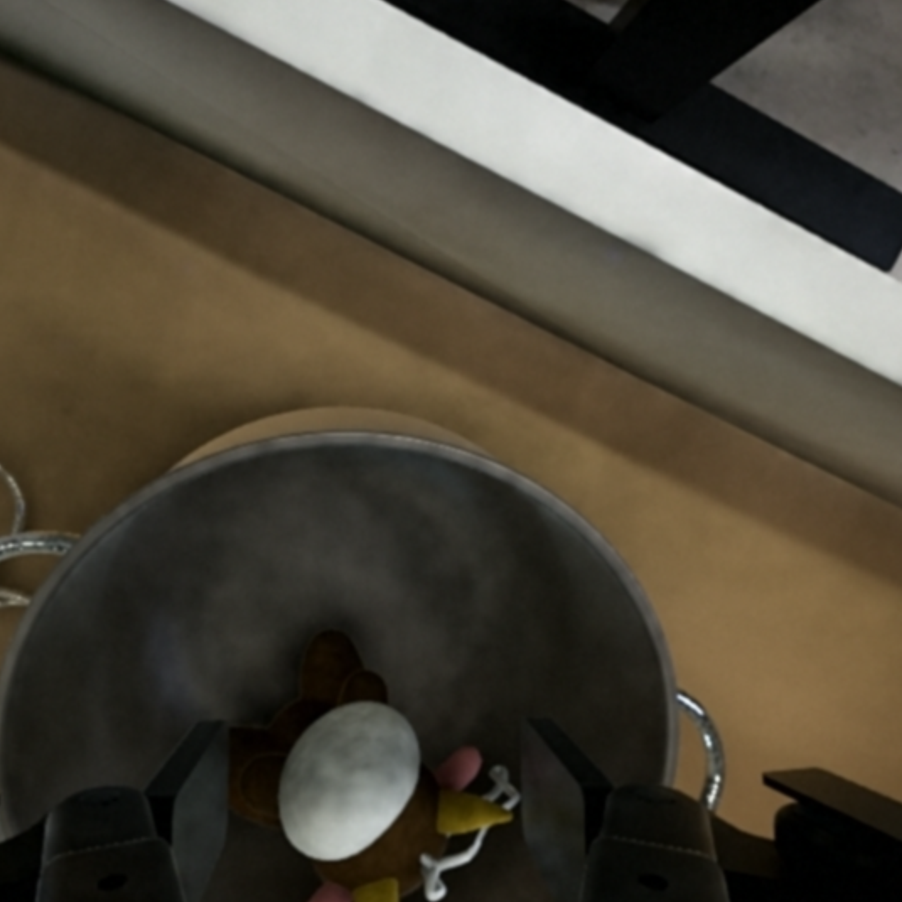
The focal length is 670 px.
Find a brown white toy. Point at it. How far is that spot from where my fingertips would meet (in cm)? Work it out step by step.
Where the fingertips would meet: pixel (373, 763), depth ≈ 13.0 cm
Brown white toy: pixel (332, 762), depth ≈ 12.6 cm
Ahead = object depth − fingertip depth = 12.6 − 13.0 = -0.4 cm
Right of the fingertips ≈ -0.8 cm
Down from the fingertips ≈ -0.2 cm
Straight-line distance = √(ahead² + right² + down²) = √((-0.4)² + (-0.8)² + (-0.2)²) = 0.9 cm
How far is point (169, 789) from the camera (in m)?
0.094
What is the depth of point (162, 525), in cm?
15.7
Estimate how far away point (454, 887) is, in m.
0.147
